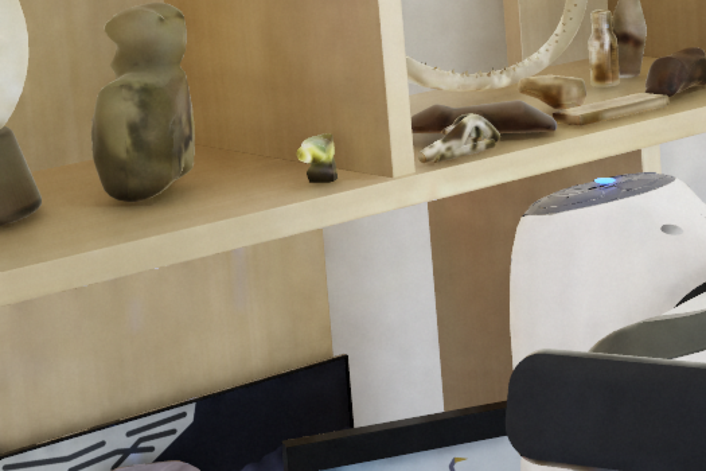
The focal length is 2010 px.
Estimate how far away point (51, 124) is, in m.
1.25
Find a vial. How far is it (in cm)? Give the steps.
Pixel: (601, 30)
Edges: (600, 9), (605, 87)
Size in pixels = sqrt((605 - 600)^2 + (87 - 9)^2) = 78 px
Actual size ≈ 5.4 cm
Distance from the camera = focal length * actual size / size in pixels = 2010 * 5.4 / 78 = 139.2 cm
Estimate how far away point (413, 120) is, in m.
1.23
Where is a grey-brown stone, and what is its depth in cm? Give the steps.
Pixel: (124, 137)
Edges: (143, 4), (143, 200)
Size in pixels = 200 - 4 = 196 px
Actual size ≈ 11.0 cm
Distance from the camera = focal length * actual size / size in pixels = 2010 * 11.0 / 196 = 112.8 cm
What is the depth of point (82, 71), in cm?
126.5
